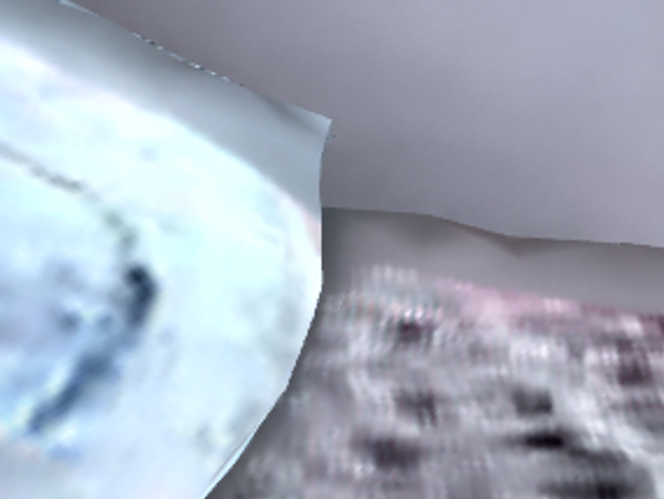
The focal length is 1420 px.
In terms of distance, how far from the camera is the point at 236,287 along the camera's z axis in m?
0.238

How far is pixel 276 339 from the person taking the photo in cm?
23.8

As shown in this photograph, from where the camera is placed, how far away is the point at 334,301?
0.259 metres

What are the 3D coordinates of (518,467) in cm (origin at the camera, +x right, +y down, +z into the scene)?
(3.0, 3.6, 23.0)

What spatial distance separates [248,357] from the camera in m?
0.231

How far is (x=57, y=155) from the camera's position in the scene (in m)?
0.245

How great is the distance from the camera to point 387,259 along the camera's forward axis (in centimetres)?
26.5

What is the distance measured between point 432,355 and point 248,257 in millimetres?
37

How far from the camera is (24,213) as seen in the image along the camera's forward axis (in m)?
0.228

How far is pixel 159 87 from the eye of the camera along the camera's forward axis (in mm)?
264

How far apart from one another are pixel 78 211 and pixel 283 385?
4.4 cm

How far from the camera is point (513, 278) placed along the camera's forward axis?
0.264 m

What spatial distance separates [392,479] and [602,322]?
0.177 ft

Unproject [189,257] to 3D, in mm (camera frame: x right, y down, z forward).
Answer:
(-23, 1, 234)

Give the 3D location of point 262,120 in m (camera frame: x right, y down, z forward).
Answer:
(-0.013, -0.025, 0.274)
